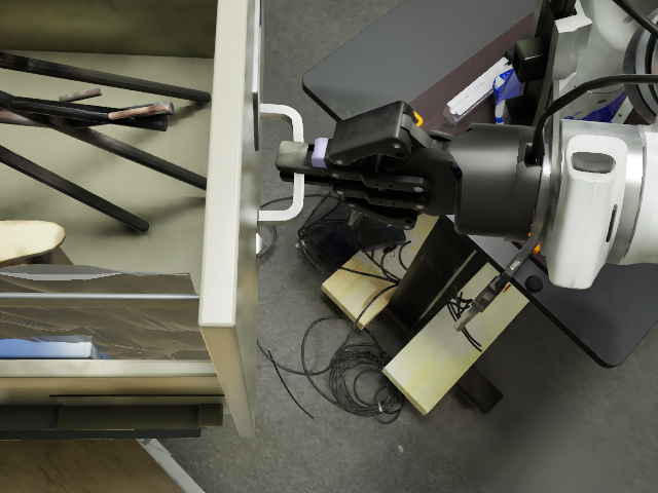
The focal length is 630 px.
Q: farther from camera: the surface at 173,133 or the black tripod at 34,115?
A: surface at 173,133
Q: How much more distant from the viewpoint is the surface at 634,298 than the surface at 613,176, in cm?
A: 53.4
Q: distance the surface at 302,151 and the black tripod at 34,115
(in cm)
A: 17.1
Q: am i right that the surface at 40,300 is further from camera than the surface at 364,320
(yes/no)
A: no
Q: Let me know the depth of the surface at 177,155. (in cm)
A: 53.7
Q: From the camera's point of view, is the surface at 302,151 more than 80 centimetres away? (yes/no)
A: no
Q: What's the length of the vector from the surface at 634,298 to the surface at 364,320, in cm?
A: 69.8
